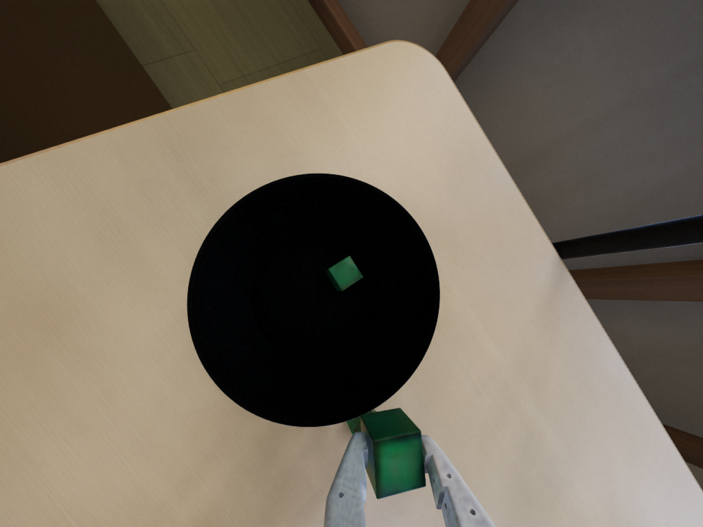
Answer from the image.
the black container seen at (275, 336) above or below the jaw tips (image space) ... Above.
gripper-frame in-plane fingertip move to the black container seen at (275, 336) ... Left by 7.1 centimetres, down by 1.1 centimetres.
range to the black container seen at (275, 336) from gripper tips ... 10.7 centimetres.
